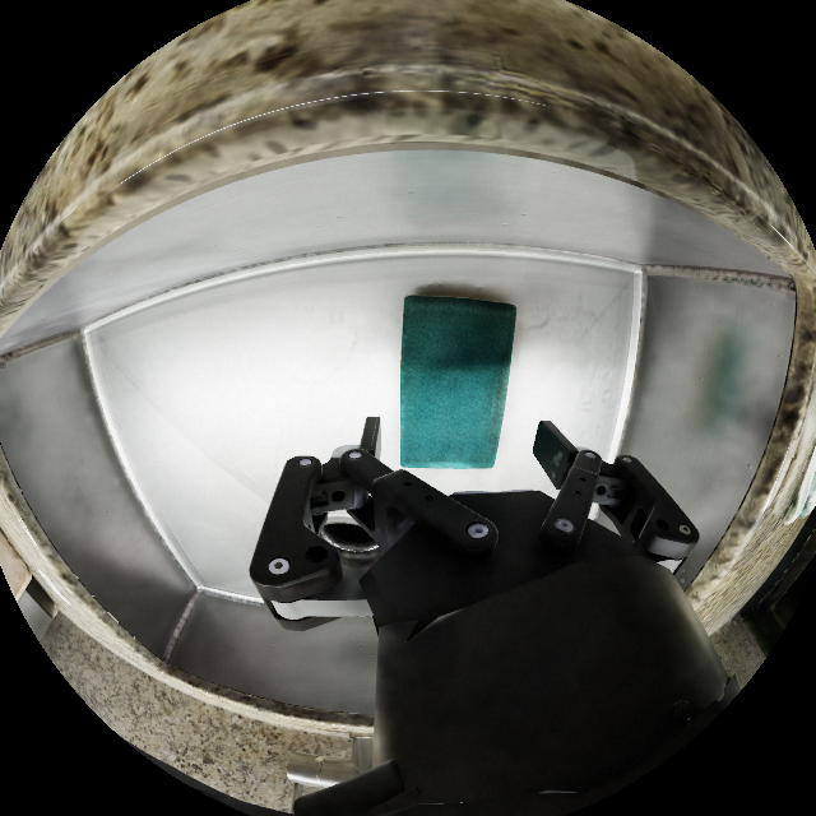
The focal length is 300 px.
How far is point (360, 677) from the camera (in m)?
0.234
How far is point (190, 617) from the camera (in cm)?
27.0
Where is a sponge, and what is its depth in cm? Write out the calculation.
Position in the image: (437, 397)
Opposite edges: (400, 380), (508, 386)
Apparent span = sqrt((508 - 400)^2 + (386 - 380)^2) = 108 px
Physical span ≈ 7.1 cm
Depth = focal length * physical span / apparent span = 300 * 7.1 / 108 = 19.7 cm
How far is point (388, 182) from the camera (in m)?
0.063
